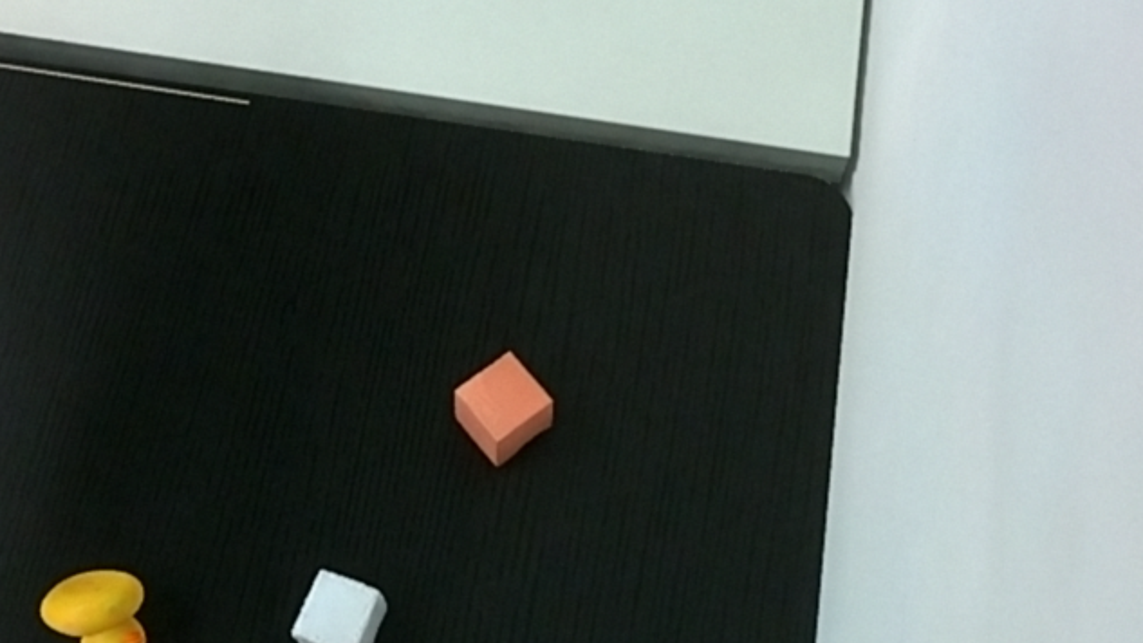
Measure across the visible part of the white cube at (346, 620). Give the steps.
Real size ≈ 3.7 cm
Edges: (305, 602), (375, 633)
Apparent size = √((375 − 305)² + (633 − 602)²) = 77 px
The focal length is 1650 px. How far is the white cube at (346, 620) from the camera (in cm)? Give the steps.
Distance from the camera = focal length × real size / apparent size = 1650 × 3.7 / 77 = 79.3 cm
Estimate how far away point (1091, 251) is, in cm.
43.2
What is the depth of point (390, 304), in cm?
85.8
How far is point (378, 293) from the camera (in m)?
0.860
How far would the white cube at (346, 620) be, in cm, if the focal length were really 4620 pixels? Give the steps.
Distance from the camera = focal length × real size / apparent size = 4620 × 3.7 / 77 = 222.0 cm
